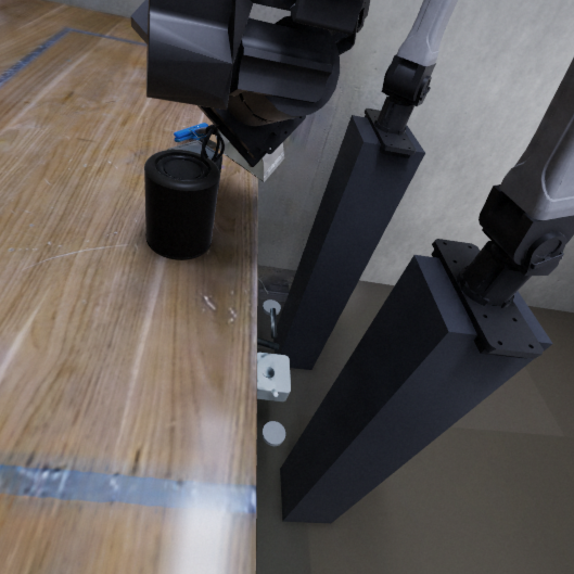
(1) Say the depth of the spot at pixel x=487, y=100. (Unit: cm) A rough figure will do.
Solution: 134 cm
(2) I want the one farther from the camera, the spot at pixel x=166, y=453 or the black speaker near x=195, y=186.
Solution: the black speaker near x=195, y=186
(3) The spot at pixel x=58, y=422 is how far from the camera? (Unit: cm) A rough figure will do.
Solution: 29 cm
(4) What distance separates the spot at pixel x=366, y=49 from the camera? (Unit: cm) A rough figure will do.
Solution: 121 cm
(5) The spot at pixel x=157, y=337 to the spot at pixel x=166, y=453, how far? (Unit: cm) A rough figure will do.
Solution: 11 cm
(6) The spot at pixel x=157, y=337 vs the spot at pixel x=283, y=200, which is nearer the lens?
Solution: the spot at pixel x=157, y=337
